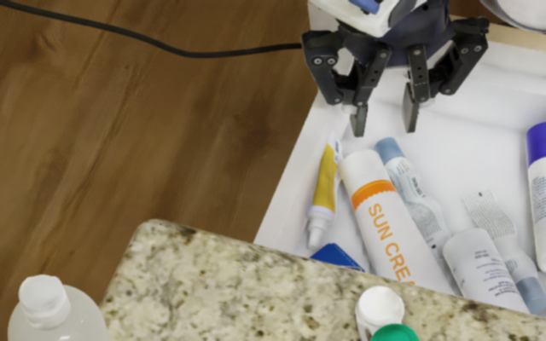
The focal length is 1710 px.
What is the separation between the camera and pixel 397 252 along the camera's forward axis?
49.57 inches

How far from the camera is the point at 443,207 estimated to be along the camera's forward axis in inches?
51.68

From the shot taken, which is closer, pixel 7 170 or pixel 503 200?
pixel 503 200

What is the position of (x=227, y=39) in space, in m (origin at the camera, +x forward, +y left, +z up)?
(2.356, 0.063, 0.181)

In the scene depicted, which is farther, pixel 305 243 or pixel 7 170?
pixel 7 170

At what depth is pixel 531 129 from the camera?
131.0 centimetres

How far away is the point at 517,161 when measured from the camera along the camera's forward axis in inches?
52.42

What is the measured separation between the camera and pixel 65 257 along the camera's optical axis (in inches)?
85.47

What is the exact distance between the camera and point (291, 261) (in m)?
1.15

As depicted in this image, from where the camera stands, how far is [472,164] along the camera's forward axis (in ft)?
4.38

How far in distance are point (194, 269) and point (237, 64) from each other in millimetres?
1196

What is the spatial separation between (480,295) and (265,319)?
18.4 cm

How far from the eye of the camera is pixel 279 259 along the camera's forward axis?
3.776 feet

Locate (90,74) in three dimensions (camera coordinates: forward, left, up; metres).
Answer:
(2.343, 0.251, 0.132)

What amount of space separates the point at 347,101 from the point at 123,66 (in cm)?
109.9

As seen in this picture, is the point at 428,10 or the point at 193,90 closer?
the point at 428,10

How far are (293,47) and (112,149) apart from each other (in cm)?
87.0
